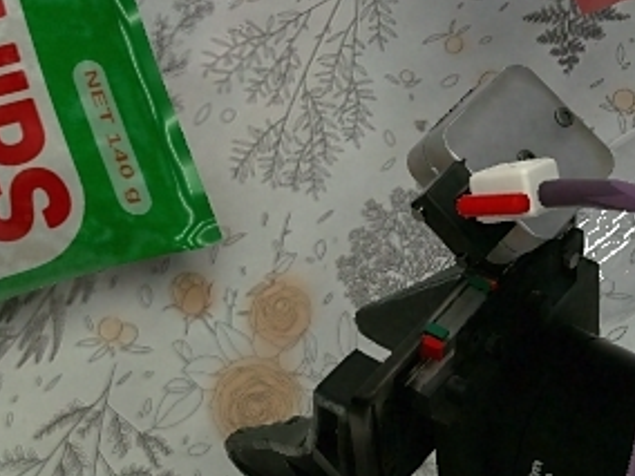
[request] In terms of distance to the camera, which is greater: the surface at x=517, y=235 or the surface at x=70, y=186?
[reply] the surface at x=70, y=186
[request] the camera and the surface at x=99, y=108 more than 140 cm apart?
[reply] no
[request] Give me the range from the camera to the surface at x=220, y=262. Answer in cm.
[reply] 69.7 cm
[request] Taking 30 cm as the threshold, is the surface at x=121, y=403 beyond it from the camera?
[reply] yes
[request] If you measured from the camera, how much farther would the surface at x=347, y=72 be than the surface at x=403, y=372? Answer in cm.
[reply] 27.1 cm
